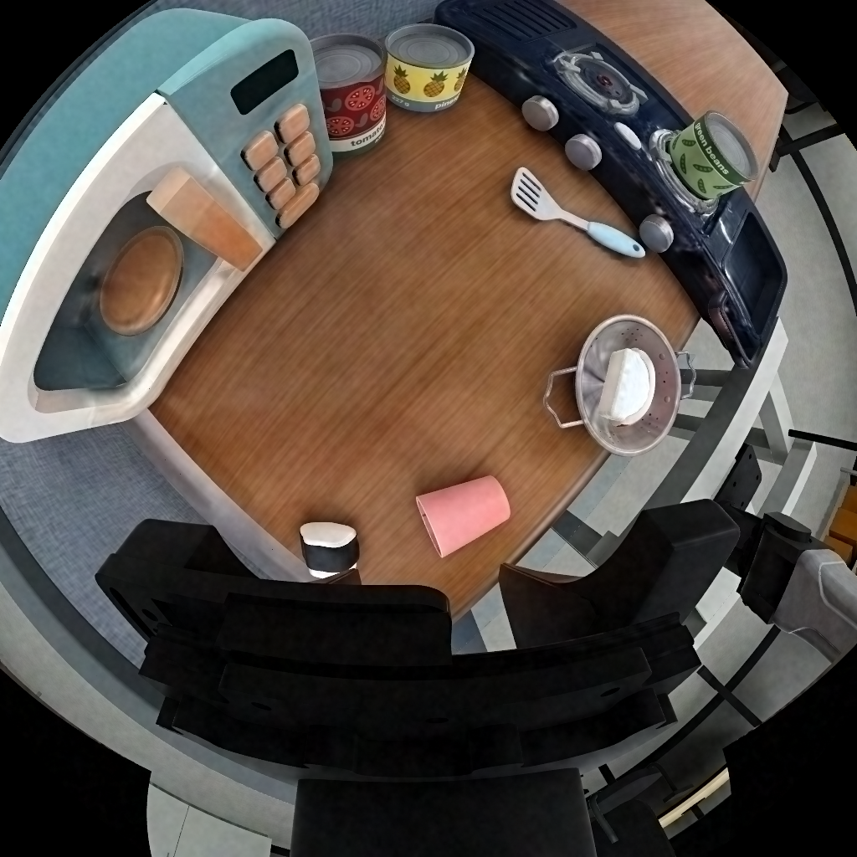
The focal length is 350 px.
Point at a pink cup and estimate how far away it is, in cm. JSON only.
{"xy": [474, 504], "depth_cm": 21.1}
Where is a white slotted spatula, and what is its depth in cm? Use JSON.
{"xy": [618, 242], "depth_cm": 22.0}
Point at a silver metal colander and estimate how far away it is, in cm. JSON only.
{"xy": [590, 373], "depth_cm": 23.6}
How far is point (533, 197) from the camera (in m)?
0.210
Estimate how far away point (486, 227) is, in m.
0.218
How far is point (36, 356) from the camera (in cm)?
7.4
